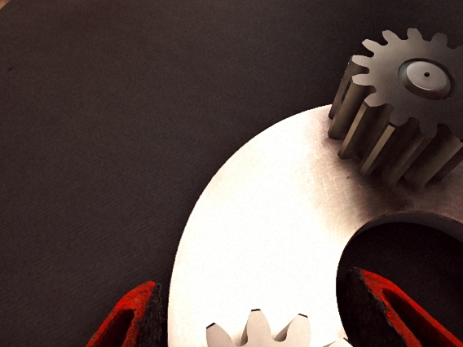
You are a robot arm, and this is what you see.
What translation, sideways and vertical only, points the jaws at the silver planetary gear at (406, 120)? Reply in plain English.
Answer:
Jog 39 mm right and 43 mm up.
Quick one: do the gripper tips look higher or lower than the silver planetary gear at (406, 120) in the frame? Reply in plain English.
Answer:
The gripper tips are lower in the frame.
